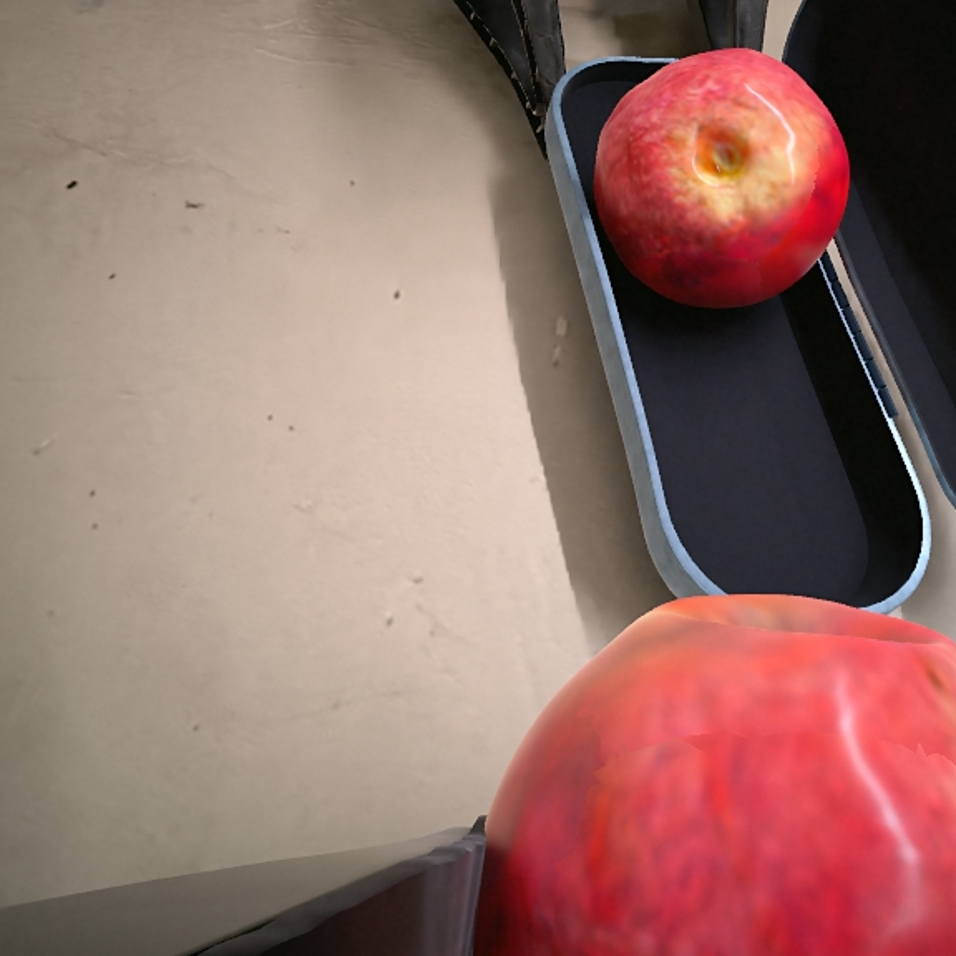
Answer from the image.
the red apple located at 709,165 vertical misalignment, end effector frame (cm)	up by 9
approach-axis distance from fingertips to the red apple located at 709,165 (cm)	12
